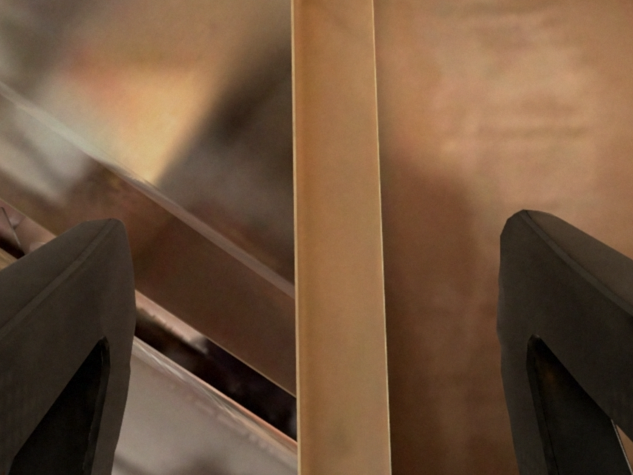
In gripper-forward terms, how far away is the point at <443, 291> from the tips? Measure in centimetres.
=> 4.3 centimetres
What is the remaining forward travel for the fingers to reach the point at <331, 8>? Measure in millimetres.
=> 47 millimetres
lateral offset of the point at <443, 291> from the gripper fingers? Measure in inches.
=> Right by 1.1 inches
